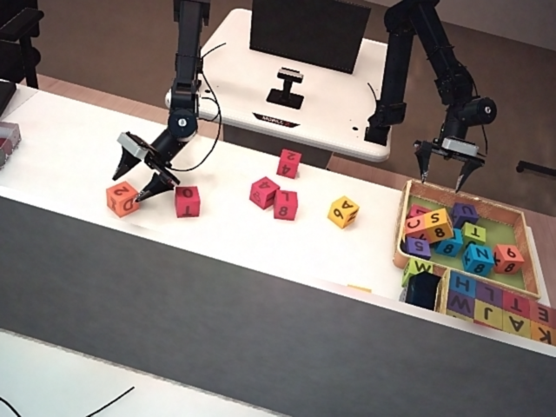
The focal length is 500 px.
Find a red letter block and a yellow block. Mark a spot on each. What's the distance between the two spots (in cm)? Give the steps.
Red letter block: pixel (192, 201), depth ≈ 110.2 cm
Yellow block: pixel (441, 221), depth ≈ 113.2 cm
Offset across the image ≈ 55.9 cm
Depth offset = 113.2 − 110.2 = 3.0 cm
Distance = √(offset across the image² + depth offset²) = √(55.9² + 3.0²) = 56.0 cm
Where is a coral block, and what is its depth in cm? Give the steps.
Position in the image: (504, 261)
Edge pixels: (508, 244), (508, 274)
Span in pixels = 274 − 244 = 30 px
True span ≈ 6.9 cm
Distance = focal length × true span ÷ span in pixels = 500 × 6.9 ÷ 30 = 115.0 cm
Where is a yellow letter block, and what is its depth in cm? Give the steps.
Position in the image: (340, 207)
Edge pixels: (334, 223), (351, 200)
Span in pixels = √((351 − 334)² + (223 − 200)²) = 29 px
True span ≈ 6.8 cm
Distance = focal length × true span ÷ span in pixels = 500 × 6.8 ÷ 29 = 117.2 cm
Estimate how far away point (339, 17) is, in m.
1.61
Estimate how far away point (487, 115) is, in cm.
113.1
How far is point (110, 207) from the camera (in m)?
1.10
